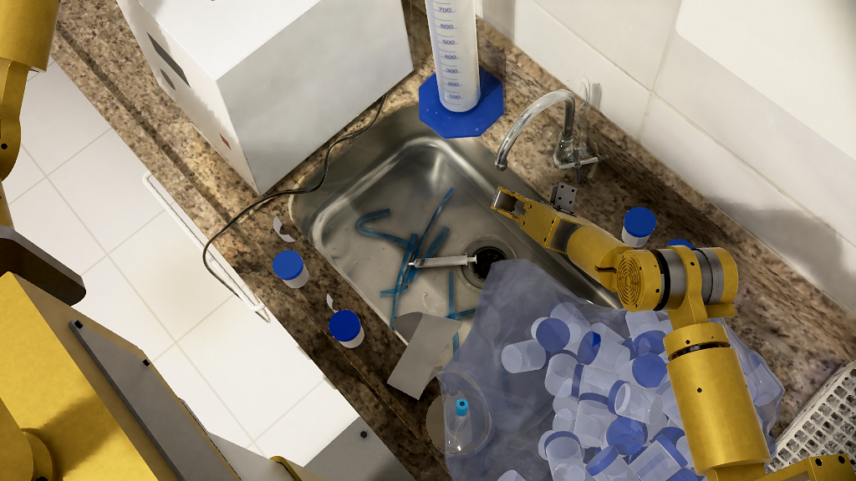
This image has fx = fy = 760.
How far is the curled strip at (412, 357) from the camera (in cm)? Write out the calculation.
Physical size ~ 12.5 cm
Edges: (400, 390), (430, 313)
Size in the image = sqrt((430 - 400)**2 + (390 - 313)**2) = 83 px
Distance = focal length * physical size / size in the image = 760 * 12.5 / 83 = 114.5 cm
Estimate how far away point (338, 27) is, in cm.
108.4
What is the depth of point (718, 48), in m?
0.690
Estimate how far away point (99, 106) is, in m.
1.339
